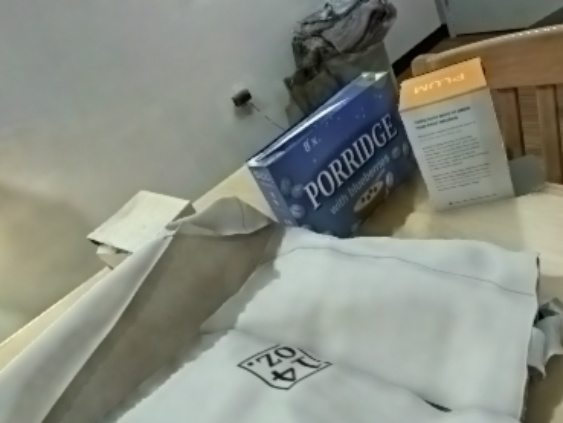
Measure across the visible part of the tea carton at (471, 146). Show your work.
Physical size ≈ 14.9 cm
Edge pixels: (444, 67), (491, 201)
Size in pixels = √((491 - 444)² + (201 - 67)²) = 142 px
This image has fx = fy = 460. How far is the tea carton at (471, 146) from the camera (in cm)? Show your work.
Depth = focal length · physical size / size in pixels = 460 · 14.9 / 142 = 48.3 cm
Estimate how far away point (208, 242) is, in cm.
44.6
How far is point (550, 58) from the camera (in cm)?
54.2
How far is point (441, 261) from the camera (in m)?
0.37
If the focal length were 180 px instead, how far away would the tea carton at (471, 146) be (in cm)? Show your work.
Depth = focal length · physical size / size in pixels = 180 · 14.9 / 142 = 18.9 cm
